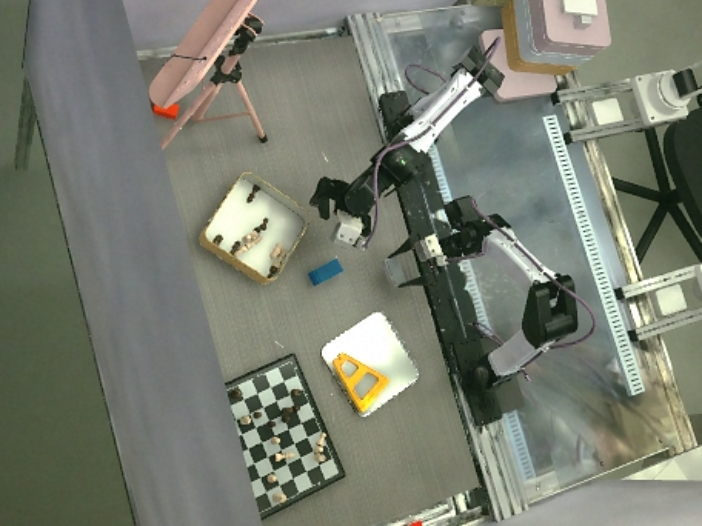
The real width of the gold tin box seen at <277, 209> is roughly 0.19 m.
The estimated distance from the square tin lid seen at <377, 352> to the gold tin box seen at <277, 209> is 0.39 m.
